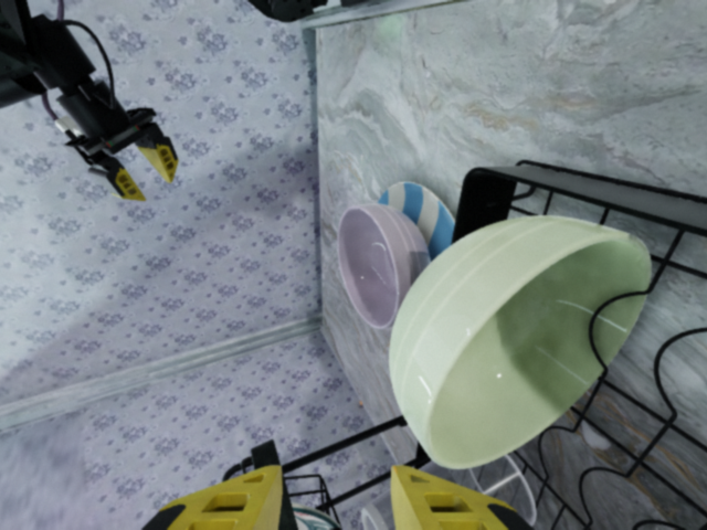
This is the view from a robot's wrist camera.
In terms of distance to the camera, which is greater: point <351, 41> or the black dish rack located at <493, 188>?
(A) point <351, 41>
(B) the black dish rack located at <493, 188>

(A)

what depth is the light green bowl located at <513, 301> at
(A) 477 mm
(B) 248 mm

(B)

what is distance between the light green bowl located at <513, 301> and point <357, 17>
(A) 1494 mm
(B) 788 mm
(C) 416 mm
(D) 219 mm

(C)

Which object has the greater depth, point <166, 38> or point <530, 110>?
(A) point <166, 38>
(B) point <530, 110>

(A)

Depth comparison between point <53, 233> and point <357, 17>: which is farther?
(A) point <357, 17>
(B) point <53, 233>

(B)

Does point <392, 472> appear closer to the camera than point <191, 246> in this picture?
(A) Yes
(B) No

(A)

